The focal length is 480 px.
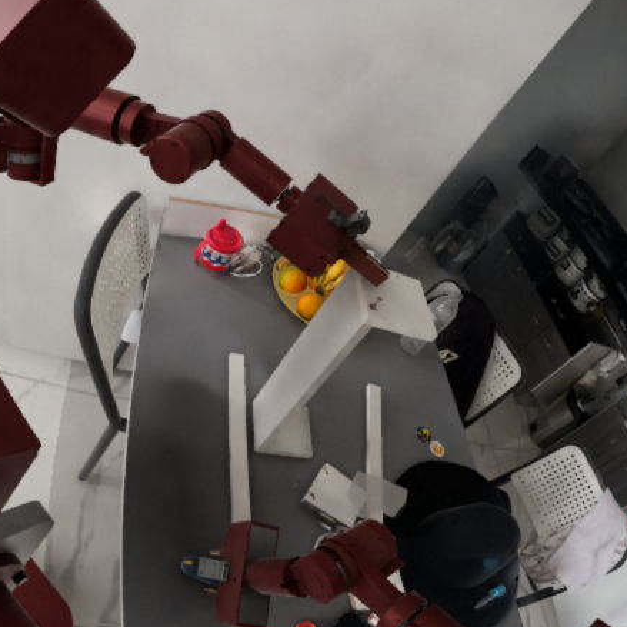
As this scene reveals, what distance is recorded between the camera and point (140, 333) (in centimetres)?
89.7

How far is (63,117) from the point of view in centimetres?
20.8

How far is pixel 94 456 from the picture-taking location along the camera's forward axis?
1189 mm

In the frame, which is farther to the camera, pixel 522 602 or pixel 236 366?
pixel 522 602

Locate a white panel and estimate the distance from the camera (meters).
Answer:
(334, 512), 0.822 meters

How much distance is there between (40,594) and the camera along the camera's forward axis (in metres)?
0.873

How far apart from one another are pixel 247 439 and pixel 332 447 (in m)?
0.180

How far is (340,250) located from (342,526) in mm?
524

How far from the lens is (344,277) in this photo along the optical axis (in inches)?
26.65

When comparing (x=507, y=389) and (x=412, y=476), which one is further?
(x=507, y=389)

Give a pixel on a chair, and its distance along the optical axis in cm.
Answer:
[100,243], 92.0 cm

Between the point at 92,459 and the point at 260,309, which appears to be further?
the point at 92,459

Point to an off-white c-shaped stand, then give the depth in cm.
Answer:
(359, 312), 61.4 cm

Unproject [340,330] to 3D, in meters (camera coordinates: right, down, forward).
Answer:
(0.037, 0.023, 0.649)

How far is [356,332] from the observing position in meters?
0.609

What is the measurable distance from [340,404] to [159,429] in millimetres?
402

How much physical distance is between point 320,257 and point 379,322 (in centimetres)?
12.0

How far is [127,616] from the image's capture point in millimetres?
560

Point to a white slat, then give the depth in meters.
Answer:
(374, 393), 1.068 meters

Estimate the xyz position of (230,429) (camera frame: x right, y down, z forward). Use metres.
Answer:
(-0.154, 0.210, 0.845)

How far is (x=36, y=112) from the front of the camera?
0.193m
